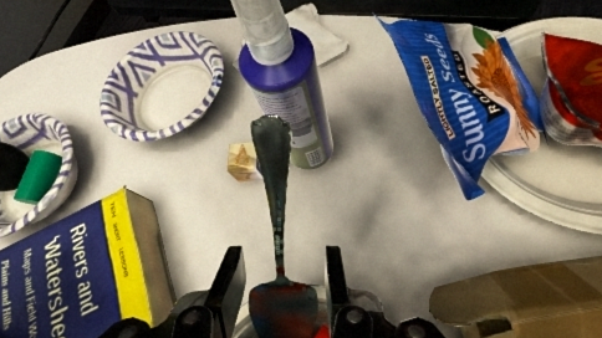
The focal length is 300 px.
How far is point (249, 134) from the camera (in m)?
0.343
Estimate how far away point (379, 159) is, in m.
0.306
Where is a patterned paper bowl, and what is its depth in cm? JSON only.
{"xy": [147, 97], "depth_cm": 38.6}
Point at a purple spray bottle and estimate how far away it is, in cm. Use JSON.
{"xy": [285, 61], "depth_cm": 18.8}
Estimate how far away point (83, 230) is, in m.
0.281
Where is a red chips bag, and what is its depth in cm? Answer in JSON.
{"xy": [592, 113], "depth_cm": 23.7}
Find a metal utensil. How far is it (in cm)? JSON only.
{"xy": [292, 324], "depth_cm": 21.9}
